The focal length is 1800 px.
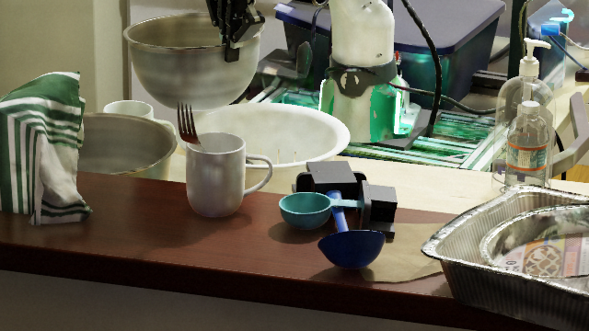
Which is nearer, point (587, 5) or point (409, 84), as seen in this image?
point (409, 84)

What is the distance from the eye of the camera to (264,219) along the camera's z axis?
2.453m

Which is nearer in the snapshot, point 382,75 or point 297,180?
point 297,180

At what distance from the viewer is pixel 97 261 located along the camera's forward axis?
234.4cm

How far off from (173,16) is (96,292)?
56.7 centimetres

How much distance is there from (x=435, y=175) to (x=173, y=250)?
30.39 inches

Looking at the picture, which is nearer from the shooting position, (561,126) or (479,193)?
(479,193)

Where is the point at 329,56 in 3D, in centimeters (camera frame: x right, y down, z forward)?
(6.5, -20.5, 337.9)

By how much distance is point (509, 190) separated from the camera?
2.428 meters

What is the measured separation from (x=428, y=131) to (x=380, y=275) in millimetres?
999

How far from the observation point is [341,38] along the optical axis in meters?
3.168

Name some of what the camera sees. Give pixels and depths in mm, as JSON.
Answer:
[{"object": "plastic water bottle", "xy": [529, 151], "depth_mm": 2769}, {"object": "blue plastic scoop", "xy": [344, 251], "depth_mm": 2268}, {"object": "fork", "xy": [185, 135], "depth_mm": 2368}, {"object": "white mug", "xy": [206, 181], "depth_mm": 2422}, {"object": "turquoise scoop", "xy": [311, 212], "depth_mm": 2396}, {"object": "green striped towel", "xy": [46, 140], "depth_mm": 2410}]

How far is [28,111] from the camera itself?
2414mm

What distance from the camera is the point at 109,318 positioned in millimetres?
2448

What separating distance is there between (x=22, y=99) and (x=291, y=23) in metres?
1.177

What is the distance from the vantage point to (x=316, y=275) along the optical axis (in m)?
2.296

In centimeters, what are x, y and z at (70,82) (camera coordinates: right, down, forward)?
(-31.1, -11.6, 249.1)

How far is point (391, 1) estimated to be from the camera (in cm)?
325.4
